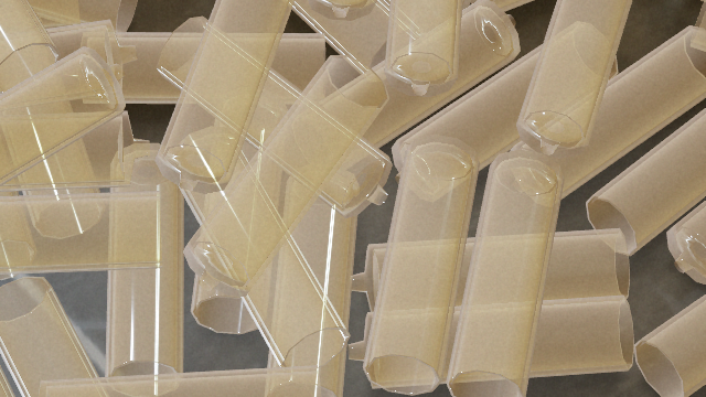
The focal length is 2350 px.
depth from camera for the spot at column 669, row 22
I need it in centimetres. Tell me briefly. 50.1 cm, roughly.
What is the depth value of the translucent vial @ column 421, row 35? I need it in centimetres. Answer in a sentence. It's about 45.8 cm away.
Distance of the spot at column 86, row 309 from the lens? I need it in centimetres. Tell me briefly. 45.4 cm or so.
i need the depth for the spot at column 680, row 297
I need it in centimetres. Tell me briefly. Around 46.1 cm.
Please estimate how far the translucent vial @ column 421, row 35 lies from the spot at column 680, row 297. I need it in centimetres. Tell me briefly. Somewhere around 7.2 cm.
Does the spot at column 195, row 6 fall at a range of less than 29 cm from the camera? No
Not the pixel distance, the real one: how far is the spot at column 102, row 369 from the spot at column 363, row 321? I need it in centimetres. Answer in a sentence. I'd say 5.1 cm.
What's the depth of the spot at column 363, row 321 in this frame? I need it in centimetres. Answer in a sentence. It's roughly 45.5 cm from the lens.
